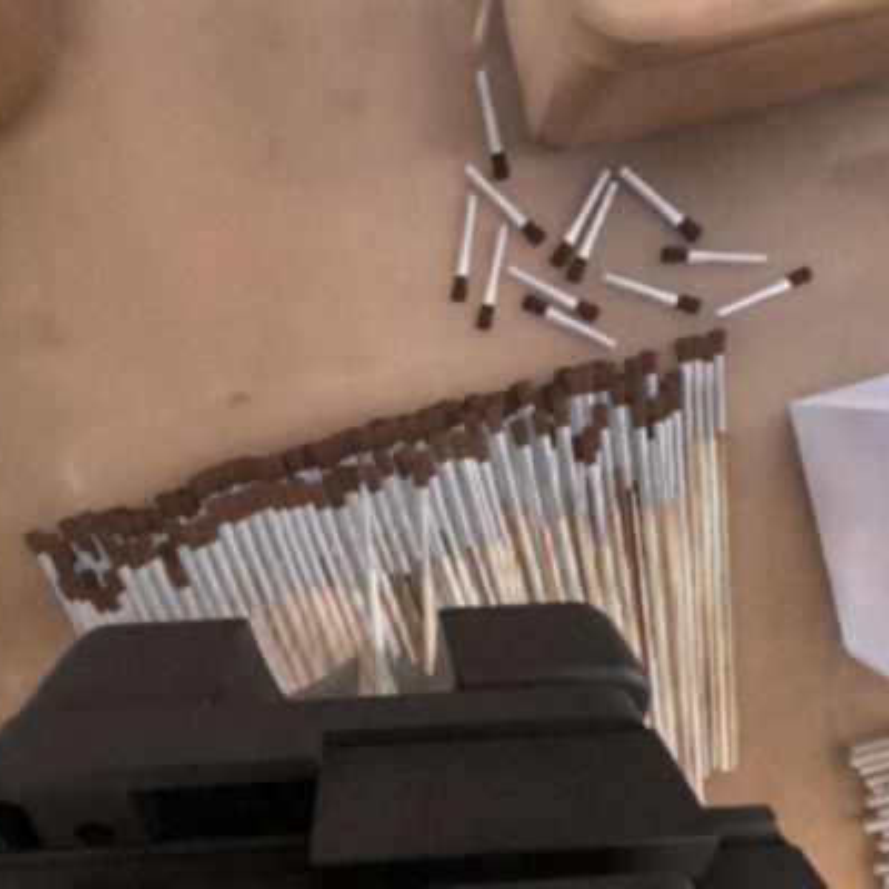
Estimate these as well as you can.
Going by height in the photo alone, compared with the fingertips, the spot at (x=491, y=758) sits lower.
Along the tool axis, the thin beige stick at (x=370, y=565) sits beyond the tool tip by 1 cm.
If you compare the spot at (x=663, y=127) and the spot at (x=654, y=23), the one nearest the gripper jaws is the spot at (x=654, y=23).
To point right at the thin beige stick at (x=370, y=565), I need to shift 0 cm to the left and 4 cm up.
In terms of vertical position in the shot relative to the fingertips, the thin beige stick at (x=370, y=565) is further up.
